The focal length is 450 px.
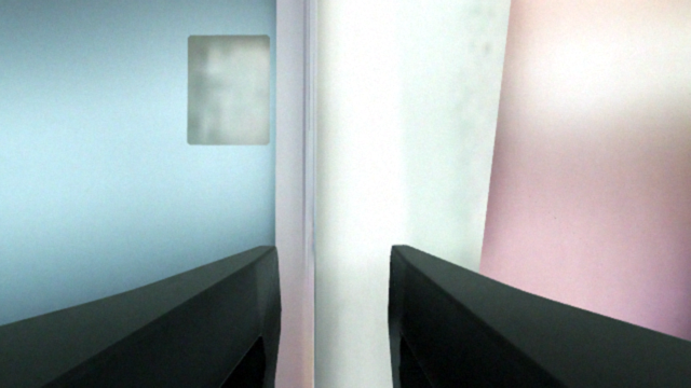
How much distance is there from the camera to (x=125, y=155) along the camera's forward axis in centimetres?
9.8

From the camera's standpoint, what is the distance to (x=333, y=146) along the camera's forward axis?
9.9 cm

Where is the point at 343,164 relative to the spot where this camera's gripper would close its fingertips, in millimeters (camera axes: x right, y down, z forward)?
(1, -21, 27)

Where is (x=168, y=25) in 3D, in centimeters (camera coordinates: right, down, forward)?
(-3.8, -3.7, 9.8)

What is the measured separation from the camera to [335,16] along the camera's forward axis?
99mm

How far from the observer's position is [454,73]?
0.098m

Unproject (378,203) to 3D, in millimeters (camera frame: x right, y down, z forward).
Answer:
(7, 2, 99)

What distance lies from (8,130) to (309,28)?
0.070 metres

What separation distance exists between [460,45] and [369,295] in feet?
0.191

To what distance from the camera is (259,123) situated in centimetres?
9.7

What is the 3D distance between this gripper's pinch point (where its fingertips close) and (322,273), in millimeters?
28

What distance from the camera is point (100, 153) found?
0.098m

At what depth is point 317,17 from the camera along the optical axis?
0.099 metres

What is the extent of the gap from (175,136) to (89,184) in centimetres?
2.2

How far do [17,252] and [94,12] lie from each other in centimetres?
5.5

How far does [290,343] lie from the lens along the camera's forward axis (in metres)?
0.095

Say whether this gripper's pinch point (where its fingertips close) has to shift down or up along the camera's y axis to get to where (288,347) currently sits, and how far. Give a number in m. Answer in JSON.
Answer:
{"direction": "down", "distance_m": 0.018}

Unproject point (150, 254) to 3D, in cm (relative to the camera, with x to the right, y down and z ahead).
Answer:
(-4.2, 1.3, 9.8)

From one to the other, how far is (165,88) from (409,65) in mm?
53

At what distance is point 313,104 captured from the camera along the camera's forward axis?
0.297ft

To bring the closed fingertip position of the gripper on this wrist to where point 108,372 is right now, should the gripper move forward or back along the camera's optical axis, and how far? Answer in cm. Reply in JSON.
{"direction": "back", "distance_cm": 4.9}
